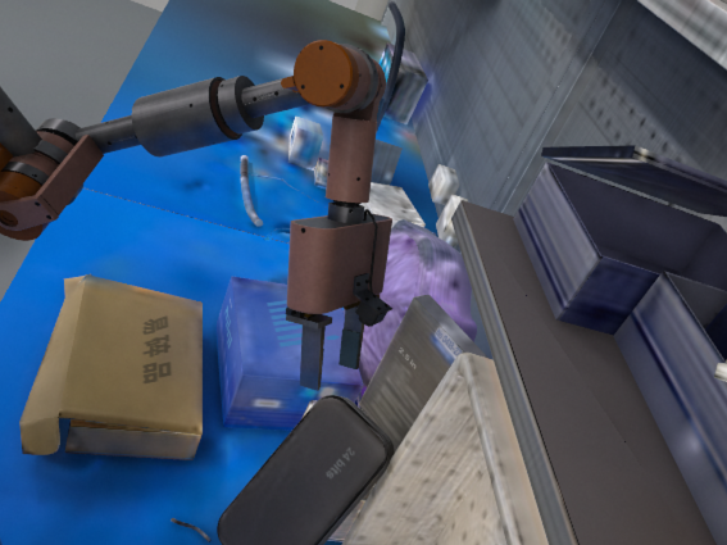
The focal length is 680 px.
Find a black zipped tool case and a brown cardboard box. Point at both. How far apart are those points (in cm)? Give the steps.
Black zipped tool case: at (335, 461), depth ≈ 73.2 cm
Brown cardboard box: at (95, 349), depth ≈ 82.4 cm
Gap across the image ≈ 32.4 cm
Depth gap = 82.4 - 73.2 = 9.2 cm
Distance = √(gap across the image² + depth gap²) = √(32.4² + 9.2²) = 33.7 cm
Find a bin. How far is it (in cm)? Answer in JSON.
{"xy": [614, 236], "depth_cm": 65.5}
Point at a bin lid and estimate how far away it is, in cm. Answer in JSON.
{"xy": [664, 178], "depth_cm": 51.3}
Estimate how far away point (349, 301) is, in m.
0.681
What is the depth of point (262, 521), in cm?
74.0
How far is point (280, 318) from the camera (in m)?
0.943
